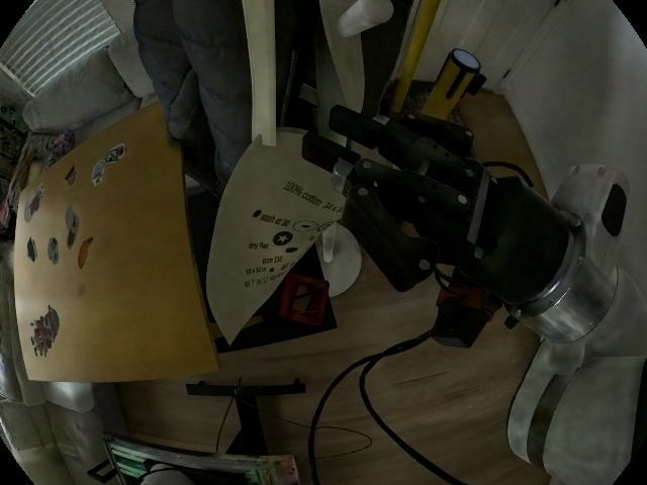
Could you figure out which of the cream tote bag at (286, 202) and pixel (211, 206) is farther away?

Pixel (211, 206).

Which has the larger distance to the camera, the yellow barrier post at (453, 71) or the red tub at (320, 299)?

The red tub.

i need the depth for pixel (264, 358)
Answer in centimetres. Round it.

117 cm.

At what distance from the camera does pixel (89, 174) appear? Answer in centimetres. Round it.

36 cm.

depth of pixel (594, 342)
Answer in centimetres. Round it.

10 cm.

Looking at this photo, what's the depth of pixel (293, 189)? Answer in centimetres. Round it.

30 cm.

